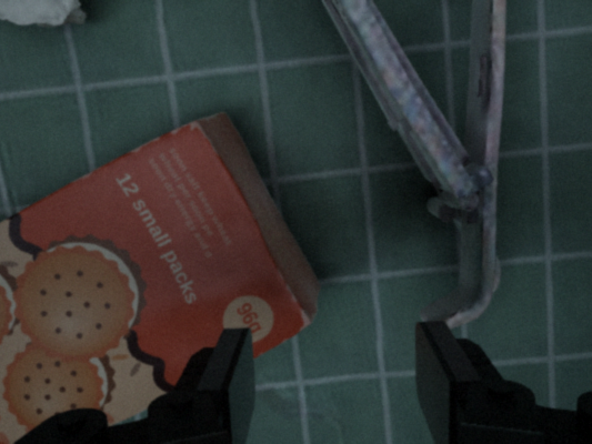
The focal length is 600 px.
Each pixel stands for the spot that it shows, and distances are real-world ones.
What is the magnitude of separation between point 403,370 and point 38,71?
0.670ft

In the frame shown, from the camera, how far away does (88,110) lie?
0.253 meters

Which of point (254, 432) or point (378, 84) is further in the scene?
point (254, 432)

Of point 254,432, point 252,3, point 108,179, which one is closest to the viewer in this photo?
point 108,179

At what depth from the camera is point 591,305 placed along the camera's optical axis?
0.262 m

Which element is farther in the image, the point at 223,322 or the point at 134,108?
the point at 134,108

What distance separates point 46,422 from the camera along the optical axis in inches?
4.27

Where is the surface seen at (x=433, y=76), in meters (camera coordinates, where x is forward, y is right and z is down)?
(0.245, 0.057, -0.061)

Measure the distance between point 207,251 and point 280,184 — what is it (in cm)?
5.8

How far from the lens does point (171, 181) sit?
0.206 meters

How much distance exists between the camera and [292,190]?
256 mm

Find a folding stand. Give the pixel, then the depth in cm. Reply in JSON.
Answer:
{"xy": [445, 165], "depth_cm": 19.3}

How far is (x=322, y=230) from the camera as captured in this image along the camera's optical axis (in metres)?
0.260

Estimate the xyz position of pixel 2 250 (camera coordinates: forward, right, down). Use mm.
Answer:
(212, -103, 10)

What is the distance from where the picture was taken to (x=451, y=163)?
0.193 meters

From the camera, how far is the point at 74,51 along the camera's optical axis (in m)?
0.249

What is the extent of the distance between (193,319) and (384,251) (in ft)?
0.298

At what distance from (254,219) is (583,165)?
0.474 feet
